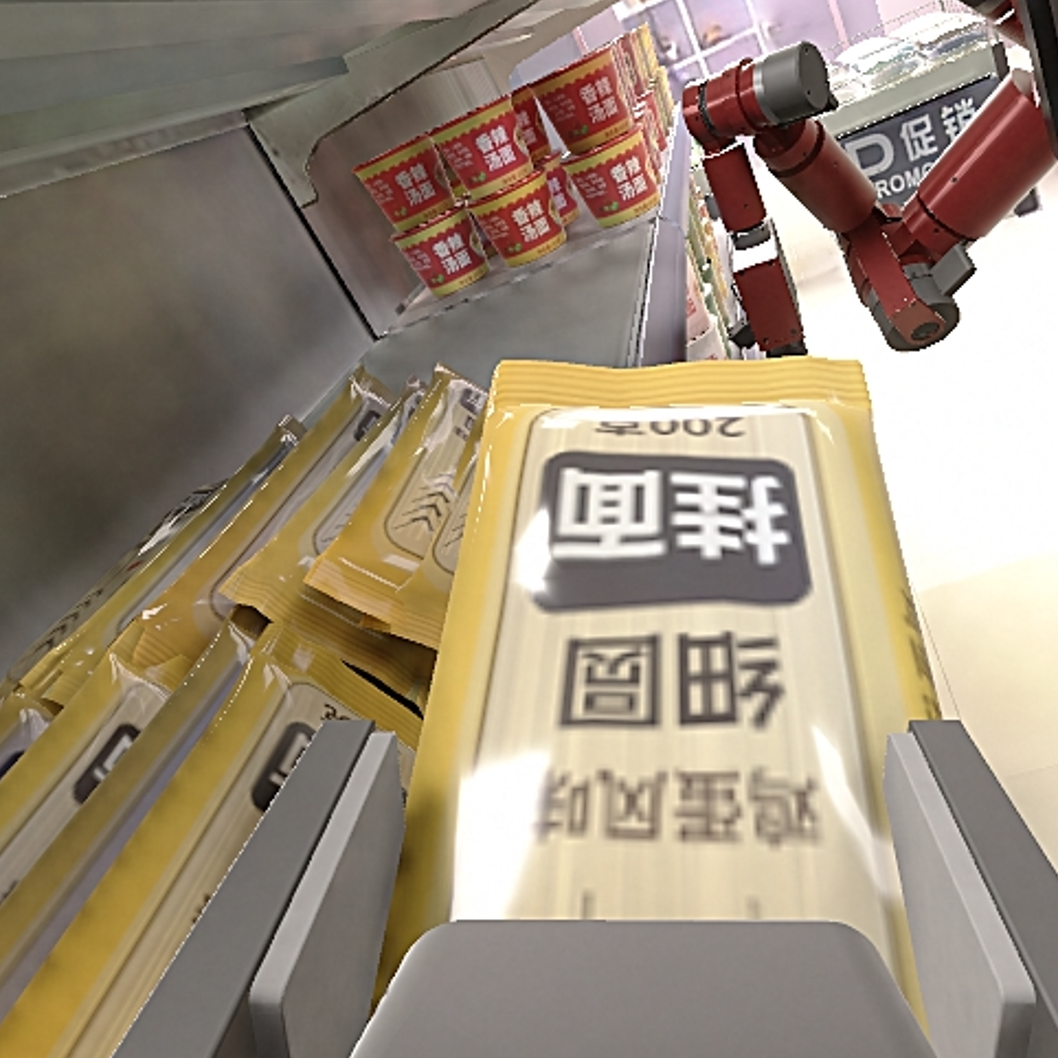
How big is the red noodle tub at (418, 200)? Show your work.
Physical size ≈ 9.5 cm
Opposite edges: (389, 151), (424, 223)
Size in pixels = √((424 - 389)² + (223 - 151)²) = 80 px
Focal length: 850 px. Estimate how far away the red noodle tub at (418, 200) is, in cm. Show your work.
Depth = focal length · physical size / size in pixels = 850 · 9.5 / 80 = 100.9 cm
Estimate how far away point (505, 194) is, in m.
1.035
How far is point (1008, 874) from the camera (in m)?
0.085
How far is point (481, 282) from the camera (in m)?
1.111
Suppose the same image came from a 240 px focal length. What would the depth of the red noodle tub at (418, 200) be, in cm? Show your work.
Depth = focal length · physical size / size in pixels = 240 · 9.5 / 80 = 28.5 cm
